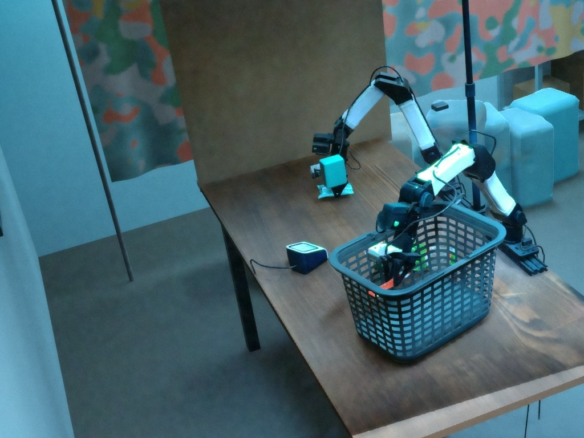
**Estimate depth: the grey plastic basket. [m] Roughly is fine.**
2.5 metres

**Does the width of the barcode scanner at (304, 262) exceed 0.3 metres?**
no

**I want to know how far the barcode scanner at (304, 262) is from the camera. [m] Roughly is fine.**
2.8 metres

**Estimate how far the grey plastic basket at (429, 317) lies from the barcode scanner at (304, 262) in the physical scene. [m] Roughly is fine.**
0.5 metres

